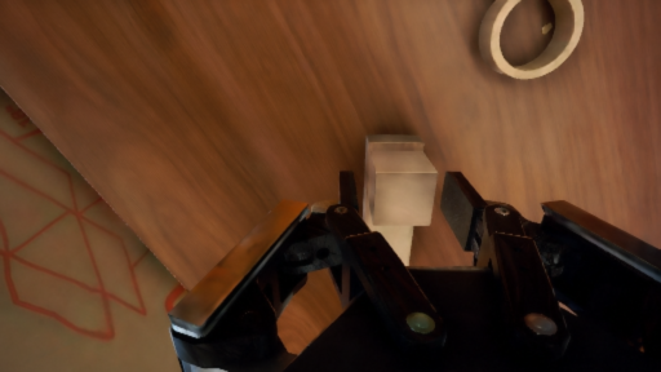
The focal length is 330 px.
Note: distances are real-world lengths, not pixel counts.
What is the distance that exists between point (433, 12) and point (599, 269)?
5.06 inches

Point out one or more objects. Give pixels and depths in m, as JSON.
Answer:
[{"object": "light wooden ring", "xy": [563, 47], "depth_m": 0.155}, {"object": "small wooden cube", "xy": [412, 202], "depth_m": 0.157}]

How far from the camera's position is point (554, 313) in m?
0.074

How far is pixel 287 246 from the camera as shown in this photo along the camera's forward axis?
0.108 m

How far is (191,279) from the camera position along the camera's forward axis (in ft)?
0.780

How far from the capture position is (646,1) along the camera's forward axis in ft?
0.519

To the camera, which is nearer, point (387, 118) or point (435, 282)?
point (435, 282)

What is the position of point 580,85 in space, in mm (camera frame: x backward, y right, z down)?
(-175, 131, -53)

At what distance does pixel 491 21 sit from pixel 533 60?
1.41 inches

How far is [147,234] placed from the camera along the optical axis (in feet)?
0.726

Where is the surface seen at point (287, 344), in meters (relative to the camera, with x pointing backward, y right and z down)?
(-0.266, -0.034, 0.126)

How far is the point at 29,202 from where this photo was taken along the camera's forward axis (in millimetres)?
187

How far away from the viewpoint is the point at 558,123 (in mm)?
184

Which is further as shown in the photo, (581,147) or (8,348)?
(581,147)

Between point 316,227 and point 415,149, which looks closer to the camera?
point 316,227

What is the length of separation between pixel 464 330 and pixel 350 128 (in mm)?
129

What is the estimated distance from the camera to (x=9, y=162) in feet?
0.605

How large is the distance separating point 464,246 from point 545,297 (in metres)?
0.061
